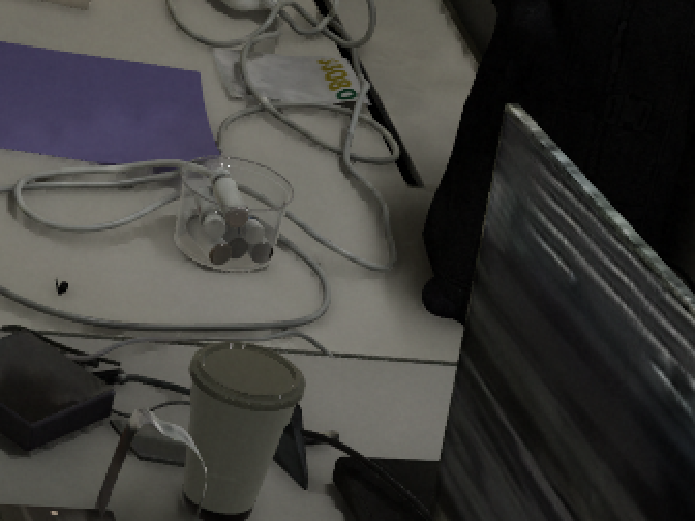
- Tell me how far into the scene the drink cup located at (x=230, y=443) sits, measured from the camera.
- The camera is 3.23 metres from the drink cup located at (x=230, y=443).
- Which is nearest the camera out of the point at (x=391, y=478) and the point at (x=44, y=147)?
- The point at (x=391, y=478) sits closer.
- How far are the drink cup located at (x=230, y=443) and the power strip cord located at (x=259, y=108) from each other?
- Estimated: 0.87 metres.
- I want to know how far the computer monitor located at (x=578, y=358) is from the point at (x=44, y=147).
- It's about 1.04 metres.
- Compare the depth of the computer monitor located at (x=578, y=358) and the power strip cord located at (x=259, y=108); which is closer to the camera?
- The computer monitor, I think.
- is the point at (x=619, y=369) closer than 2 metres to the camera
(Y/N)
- N.
